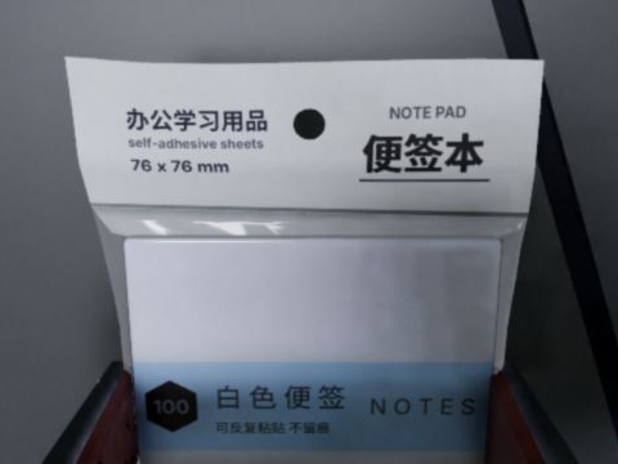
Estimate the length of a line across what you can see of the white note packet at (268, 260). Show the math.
True size ≈ 8.5 cm
Opposite edges: (105, 260), (518, 262)
Apparent size = sqrt((518 - 105)^2 + (262 - 260)^2) = 413 px
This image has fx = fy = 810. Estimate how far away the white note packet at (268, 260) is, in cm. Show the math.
Depth = focal length * true size / apparent size = 810 * 8.5 / 413 = 16.7 cm
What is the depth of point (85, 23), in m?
0.23
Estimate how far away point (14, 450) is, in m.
0.27
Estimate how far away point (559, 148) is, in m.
0.25
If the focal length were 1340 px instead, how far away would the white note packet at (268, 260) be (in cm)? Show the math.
Depth = focal length * true size / apparent size = 1340 * 8.5 / 413 = 27.6 cm
